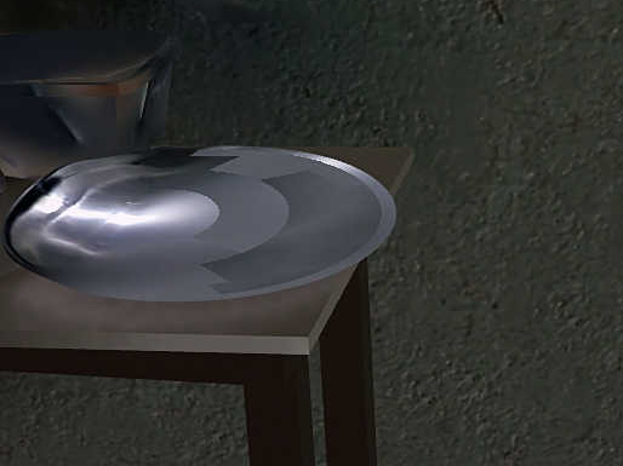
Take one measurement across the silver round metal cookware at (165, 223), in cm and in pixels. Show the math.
Physical size ≈ 28.1 cm
Edge pixels: (3, 223), (394, 223)
Apparent size = 394 − 3 = 391 px
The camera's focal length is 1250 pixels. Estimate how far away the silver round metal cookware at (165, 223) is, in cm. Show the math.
Distance = focal length × physical size / apparent size = 1250 × 28.1 / 391 = 89.8 cm
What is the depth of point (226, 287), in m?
0.817
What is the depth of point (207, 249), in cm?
89.1
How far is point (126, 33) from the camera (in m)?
1.018
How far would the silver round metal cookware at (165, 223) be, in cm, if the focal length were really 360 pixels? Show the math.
Distance = focal length × physical size / apparent size = 360 × 28.1 / 391 = 25.9 cm
